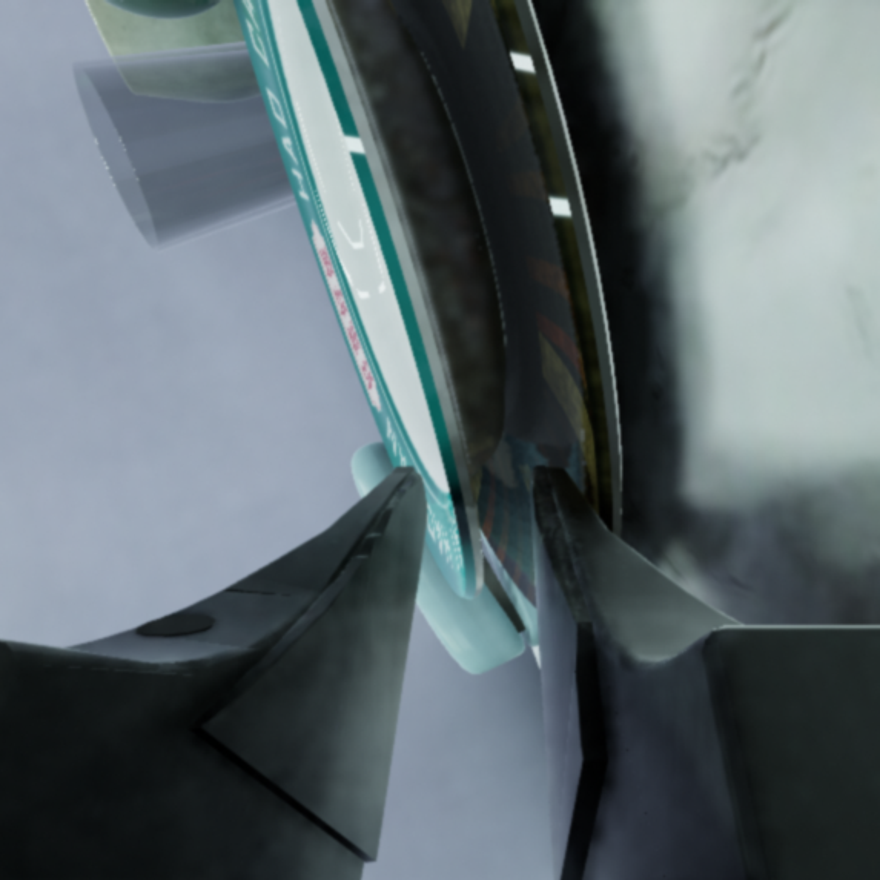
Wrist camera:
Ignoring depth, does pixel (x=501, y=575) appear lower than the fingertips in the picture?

yep

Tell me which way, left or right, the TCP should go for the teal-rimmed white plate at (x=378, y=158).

left

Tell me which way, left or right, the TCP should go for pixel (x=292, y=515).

left

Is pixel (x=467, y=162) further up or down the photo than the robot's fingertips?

up

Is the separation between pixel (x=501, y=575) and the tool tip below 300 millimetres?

yep

